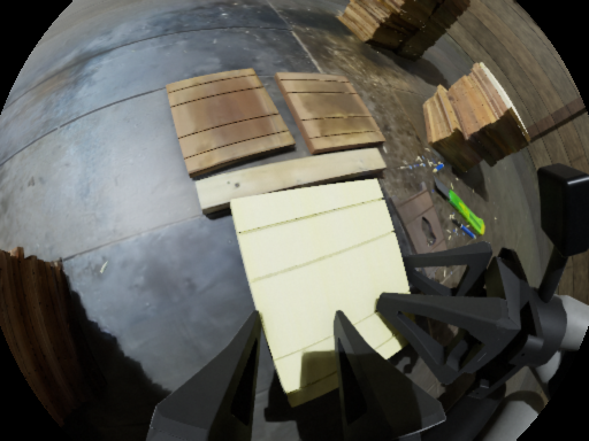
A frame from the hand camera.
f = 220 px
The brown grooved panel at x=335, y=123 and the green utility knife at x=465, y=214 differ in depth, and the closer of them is the brown grooved panel.
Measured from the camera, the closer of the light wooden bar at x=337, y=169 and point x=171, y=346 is point x=171, y=346.
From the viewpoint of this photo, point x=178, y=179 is 18.6 cm away.
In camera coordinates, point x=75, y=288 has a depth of 12.3 cm.
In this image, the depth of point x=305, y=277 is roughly 12.5 cm.
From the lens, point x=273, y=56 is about 27.2 cm away.
